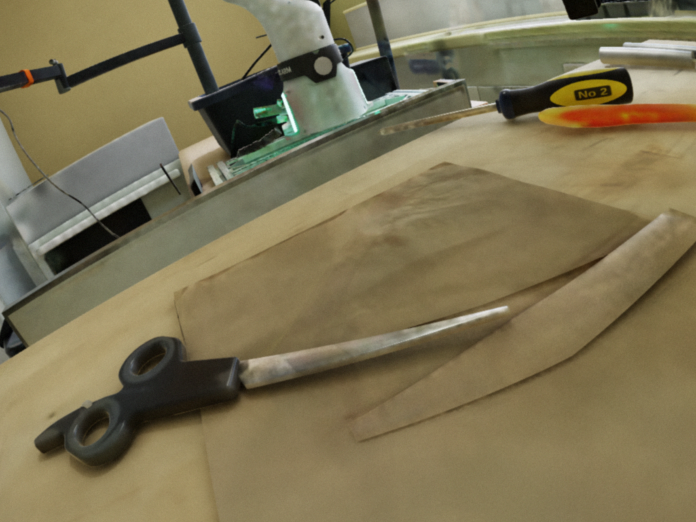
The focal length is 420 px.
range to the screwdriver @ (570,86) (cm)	23.5
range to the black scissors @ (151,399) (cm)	12.4
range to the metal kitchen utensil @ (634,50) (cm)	31.8
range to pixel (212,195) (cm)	52.1
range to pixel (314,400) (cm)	11.3
